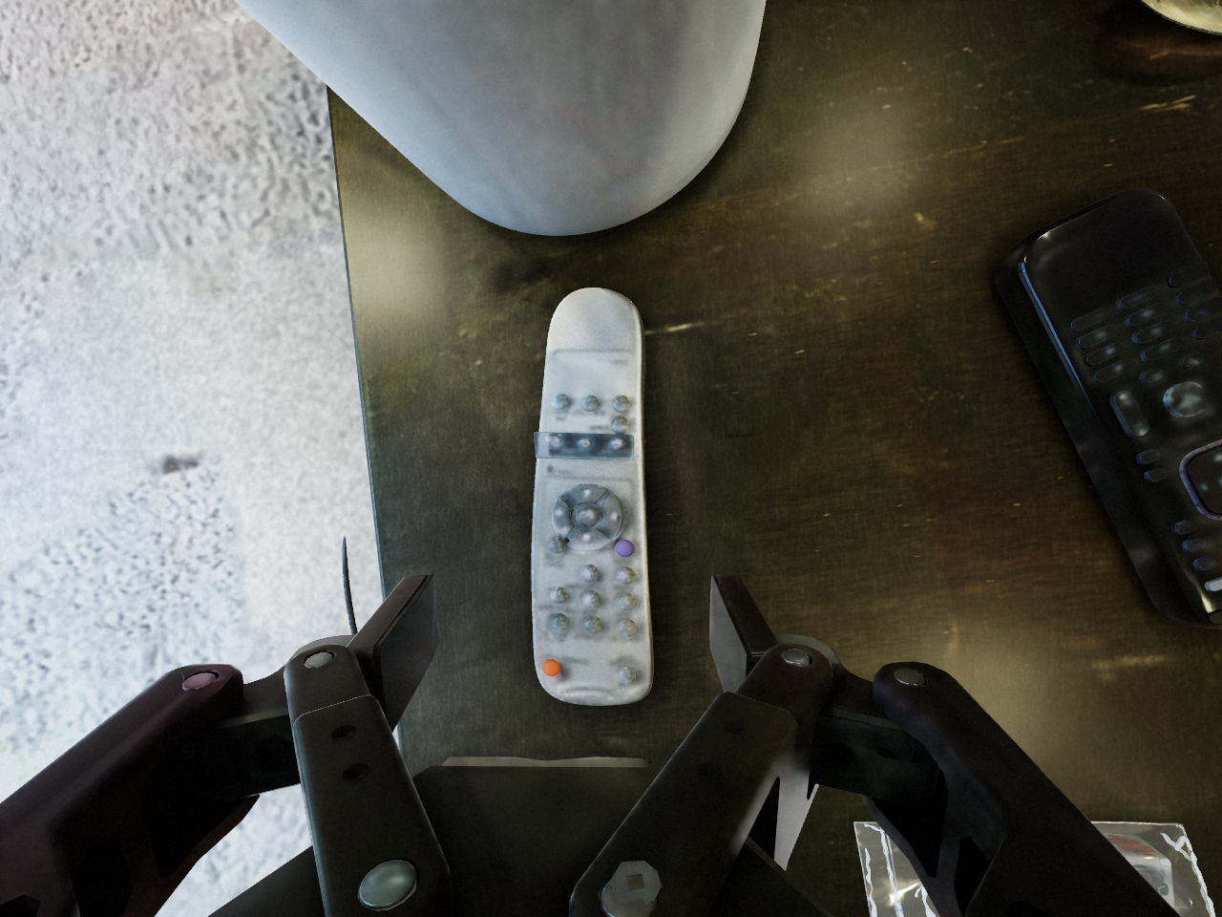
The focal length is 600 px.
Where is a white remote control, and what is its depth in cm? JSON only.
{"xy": [573, 647], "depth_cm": 23.8}
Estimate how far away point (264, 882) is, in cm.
6.9
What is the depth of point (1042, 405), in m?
0.234
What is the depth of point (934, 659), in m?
0.235
